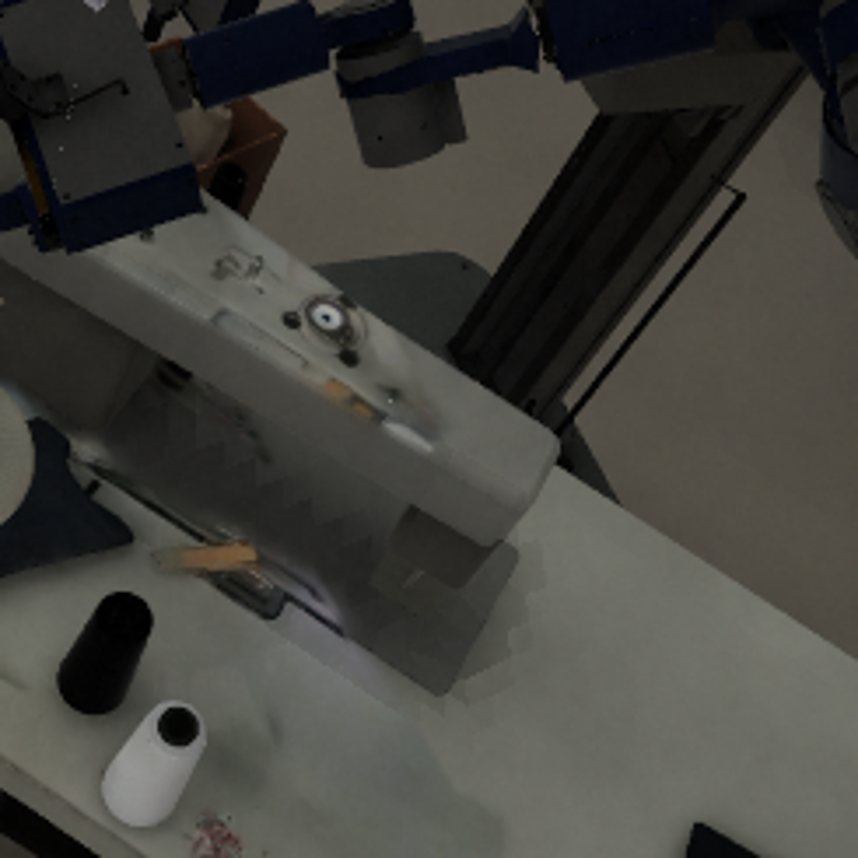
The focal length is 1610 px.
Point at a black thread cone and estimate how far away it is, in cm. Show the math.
Pixel: (113, 660)
Endpoints: (77, 634), (135, 671)
Span in pixels = sqrt((135 - 77)^2 + (671 - 634)^2) = 69 px
True span ≈ 5.0 cm
Depth = focal length * true span / span in pixels = 1610 * 5.0 / 69 = 116.7 cm
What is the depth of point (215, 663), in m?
1.256
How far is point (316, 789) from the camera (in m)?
1.219
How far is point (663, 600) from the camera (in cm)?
144.0
